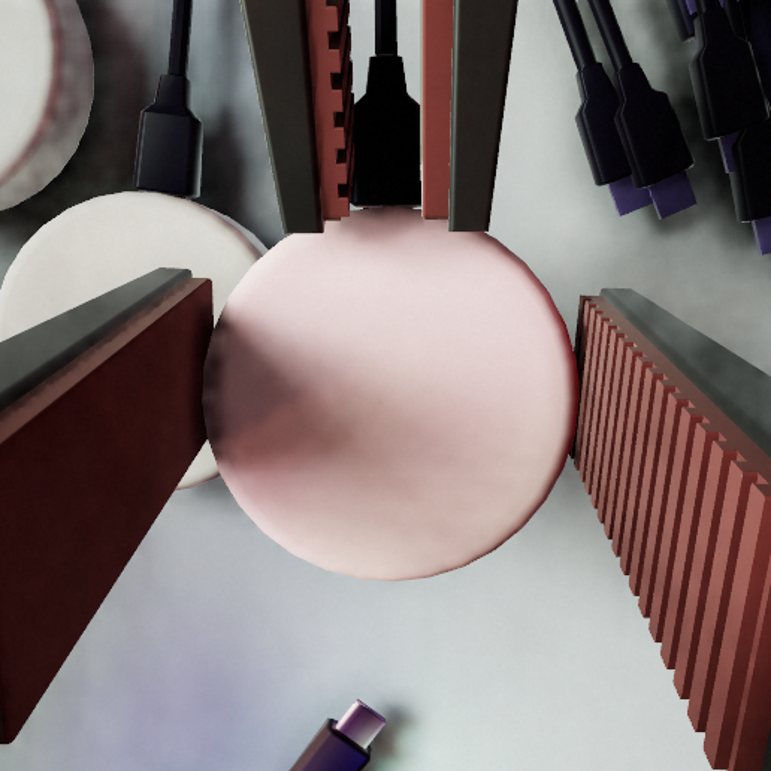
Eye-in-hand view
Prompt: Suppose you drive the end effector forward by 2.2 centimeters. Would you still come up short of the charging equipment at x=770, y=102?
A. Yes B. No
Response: A

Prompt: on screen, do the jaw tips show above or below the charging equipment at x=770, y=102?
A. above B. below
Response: B

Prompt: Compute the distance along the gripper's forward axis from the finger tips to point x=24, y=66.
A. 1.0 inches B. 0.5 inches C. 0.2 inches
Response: A

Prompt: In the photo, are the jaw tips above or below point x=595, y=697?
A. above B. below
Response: A

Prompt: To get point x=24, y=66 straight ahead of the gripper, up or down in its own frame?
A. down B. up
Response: B

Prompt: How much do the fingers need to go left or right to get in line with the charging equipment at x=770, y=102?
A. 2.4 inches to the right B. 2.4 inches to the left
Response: A

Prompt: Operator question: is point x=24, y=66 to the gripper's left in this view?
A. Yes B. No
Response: A

